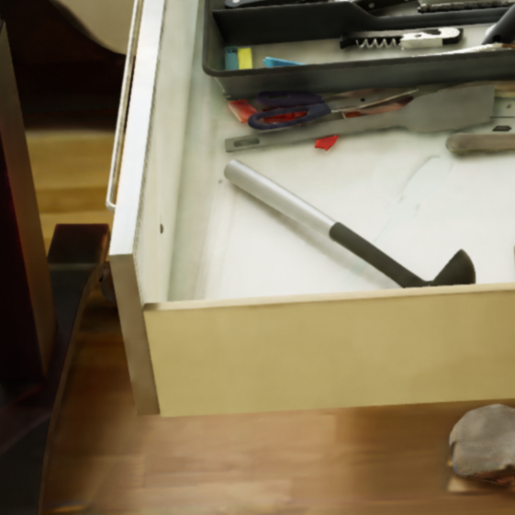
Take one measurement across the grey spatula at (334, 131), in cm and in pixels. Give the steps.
Real span ≈ 26.3 cm
Opposite edges: (226, 151), (493, 102)
Apparent span = √((493 - 226)² + (151 - 102)²) = 271 px
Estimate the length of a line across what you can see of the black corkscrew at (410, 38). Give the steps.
Real span ≈ 12.4 cm
Opposite edges: (339, 42), (463, 36)
Apparent span = √((463 - 339)² + (42 - 36)²) = 124 px
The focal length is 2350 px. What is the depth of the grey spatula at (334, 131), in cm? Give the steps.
Distance = focal length · real span / apparent span = 2350 · 26.3 / 271 = 228.1 cm
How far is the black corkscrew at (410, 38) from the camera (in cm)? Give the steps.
Distance = focal length · real span / apparent span = 2350 · 12.4 / 124 = 235.0 cm
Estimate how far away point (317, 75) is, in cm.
229.6
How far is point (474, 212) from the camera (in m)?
2.15
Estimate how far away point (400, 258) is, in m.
2.11
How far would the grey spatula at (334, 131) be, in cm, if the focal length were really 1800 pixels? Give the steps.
Distance = focal length · real span / apparent span = 1800 · 26.3 / 271 = 174.7 cm
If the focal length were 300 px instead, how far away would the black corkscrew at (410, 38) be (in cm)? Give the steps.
Distance = focal length · real span / apparent span = 300 · 12.4 / 124 = 30.0 cm
